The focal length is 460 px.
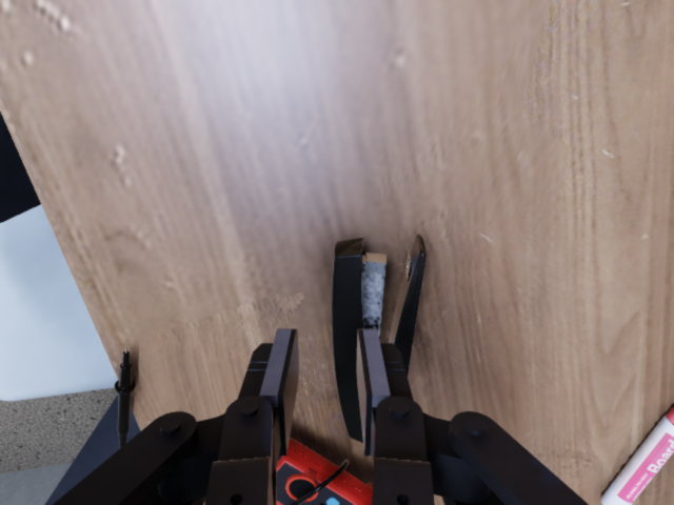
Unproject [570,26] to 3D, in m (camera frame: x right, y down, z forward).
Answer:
(0.132, -0.128, 0.260)

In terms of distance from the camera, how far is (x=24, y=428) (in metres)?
1.456

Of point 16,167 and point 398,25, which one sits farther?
point 16,167

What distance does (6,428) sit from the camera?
145.5cm

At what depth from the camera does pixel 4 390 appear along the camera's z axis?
94.2cm

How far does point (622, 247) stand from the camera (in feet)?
1.020

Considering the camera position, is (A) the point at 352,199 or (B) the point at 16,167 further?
(B) the point at 16,167

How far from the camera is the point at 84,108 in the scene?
0.903 feet

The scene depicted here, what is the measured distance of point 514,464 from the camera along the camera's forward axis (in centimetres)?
10.3

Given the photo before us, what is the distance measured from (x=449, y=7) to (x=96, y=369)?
94.5cm

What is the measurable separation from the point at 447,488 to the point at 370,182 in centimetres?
20.6

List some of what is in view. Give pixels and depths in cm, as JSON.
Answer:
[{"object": "pink marker", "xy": [640, 472], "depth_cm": 36.6}]

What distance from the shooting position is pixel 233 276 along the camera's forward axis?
317 millimetres

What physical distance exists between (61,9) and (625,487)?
0.520 m

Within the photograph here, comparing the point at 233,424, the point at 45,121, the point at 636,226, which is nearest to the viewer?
the point at 233,424

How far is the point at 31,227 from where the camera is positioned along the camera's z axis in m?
0.817

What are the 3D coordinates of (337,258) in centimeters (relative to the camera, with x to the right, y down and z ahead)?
(0.0, 0.4, 28.1)

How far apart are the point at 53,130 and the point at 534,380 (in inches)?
14.71
